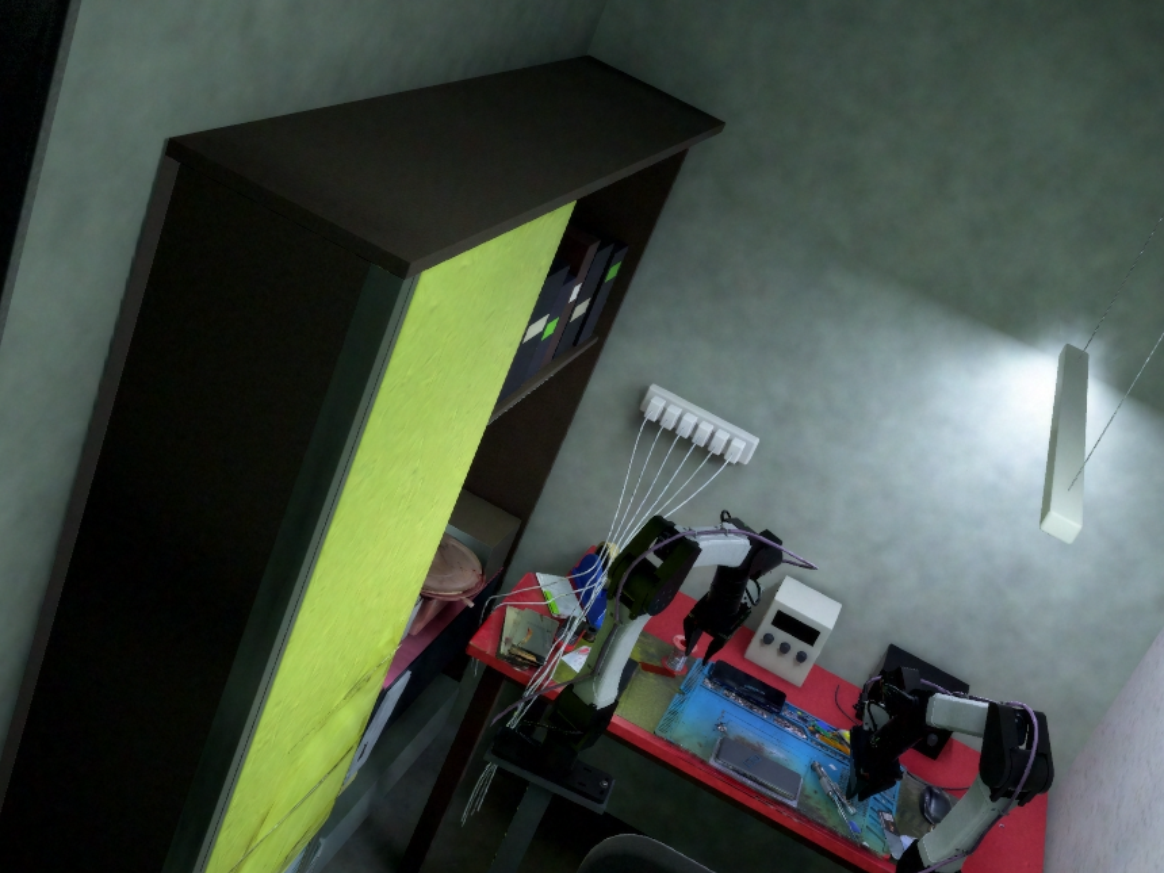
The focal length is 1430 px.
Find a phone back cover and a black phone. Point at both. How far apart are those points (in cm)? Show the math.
Phone back cover: pixel (734, 757), depth ≈ 253.1 cm
Black phone: pixel (736, 682), depth ≈ 274.4 cm
Gap across the image ≈ 9.5 cm
Depth gap = 274.4 − 253.1 = 21.3 cm
Distance = √(gap across the image² + depth gap²) = √(9.5² + 21.3²) = 23.3 cm
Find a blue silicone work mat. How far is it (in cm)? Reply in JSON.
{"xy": [699, 705], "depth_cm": 265.7}
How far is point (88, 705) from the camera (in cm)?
177.3
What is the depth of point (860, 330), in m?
2.737
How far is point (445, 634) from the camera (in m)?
2.865
